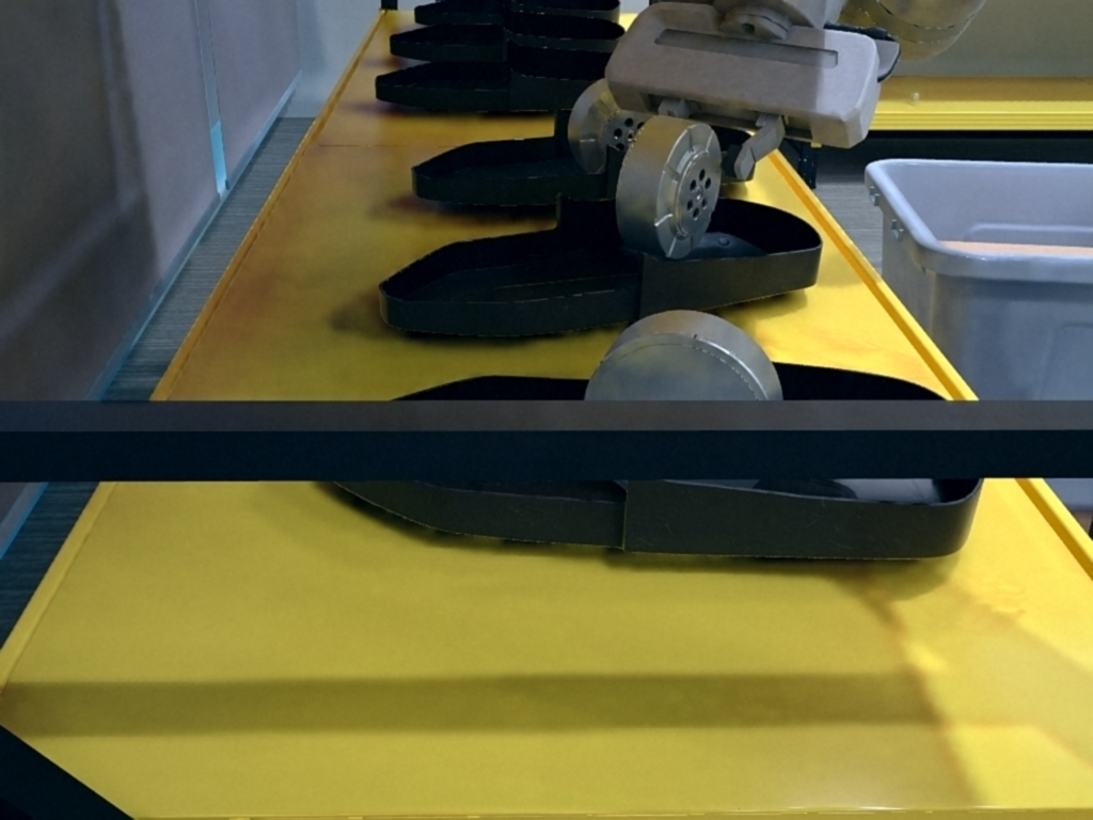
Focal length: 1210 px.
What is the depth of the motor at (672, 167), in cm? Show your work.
True span ~ 9.2 cm
Edges: (651, 254), (685, 119)
Apparent span = sqrt((685 - 651)**2 + (254 - 119)**2) = 139 px
Depth = focal length * true span / apparent span = 1210 * 9.2 / 139 = 80.1 cm
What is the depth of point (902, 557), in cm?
54.0
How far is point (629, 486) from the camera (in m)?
0.530
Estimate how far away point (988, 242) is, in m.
1.716
